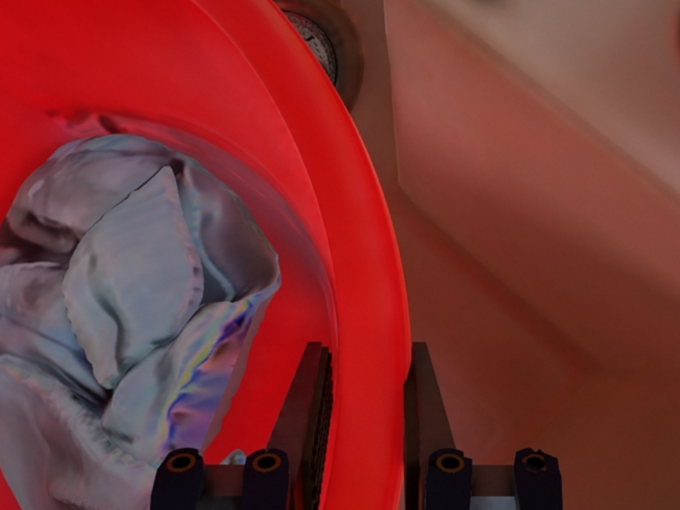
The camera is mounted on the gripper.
Input: Camera-to-spot at (540, 505) range?
Output: about 127 mm
Input: I'm trying to figure out if the spot at (278, 116) or the grey cloth near (78, 266) is closer to the camera. Which?
Output: the spot at (278, 116)
Input: Tell me the distance from the viewpoint to the spot at (427, 374).
Output: about 182 mm
Input: the spot at (125, 413) further than 200 mm from cam
Output: yep
Input: is the spot at (285, 18) behind the spot at (273, 237) depth-wise
Output: nope
Input: Report the depth value at the spot at (121, 188).
Output: about 349 mm
